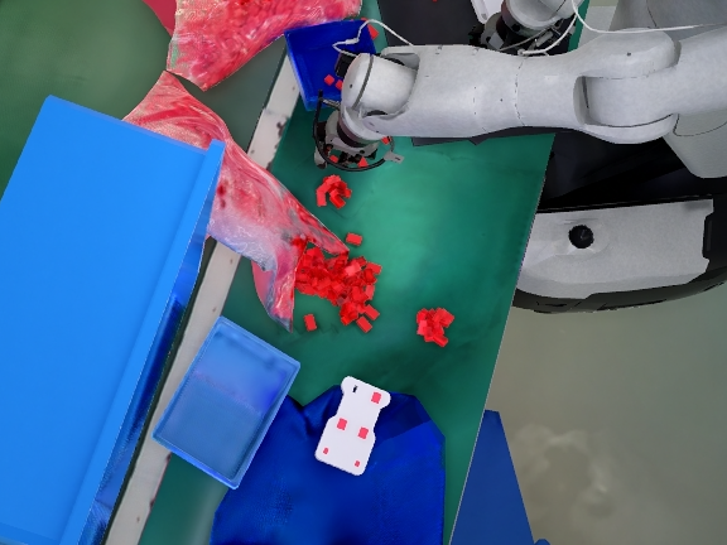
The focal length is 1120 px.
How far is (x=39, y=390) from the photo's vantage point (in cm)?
104.3

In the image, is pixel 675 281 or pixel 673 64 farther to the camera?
pixel 675 281

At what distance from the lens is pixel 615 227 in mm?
2165

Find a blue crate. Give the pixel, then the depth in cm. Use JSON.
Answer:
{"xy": [29, 372], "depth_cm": 104.5}

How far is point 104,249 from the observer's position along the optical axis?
43.07 inches

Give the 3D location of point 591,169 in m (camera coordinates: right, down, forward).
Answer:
(0.462, -0.209, 2.279)

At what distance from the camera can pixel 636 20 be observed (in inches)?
66.69

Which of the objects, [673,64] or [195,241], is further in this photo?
[195,241]

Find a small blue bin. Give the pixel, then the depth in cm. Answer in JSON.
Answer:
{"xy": [251, 394], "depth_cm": 154.9}

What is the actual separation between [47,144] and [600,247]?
128.1 centimetres

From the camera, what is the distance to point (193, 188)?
112.0 cm

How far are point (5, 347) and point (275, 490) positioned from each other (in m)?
0.562

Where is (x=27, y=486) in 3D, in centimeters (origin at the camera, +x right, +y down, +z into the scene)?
(-30.5, 19.4, 101.7)

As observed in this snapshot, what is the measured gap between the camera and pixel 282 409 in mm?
1549

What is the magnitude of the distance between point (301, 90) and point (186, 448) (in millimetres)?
556

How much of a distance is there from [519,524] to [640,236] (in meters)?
0.635

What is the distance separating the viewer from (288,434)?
154.1 cm

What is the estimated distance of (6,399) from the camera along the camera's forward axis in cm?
103.4

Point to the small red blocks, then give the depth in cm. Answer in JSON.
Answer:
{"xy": [355, 298], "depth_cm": 159.3}

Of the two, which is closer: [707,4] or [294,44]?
[707,4]
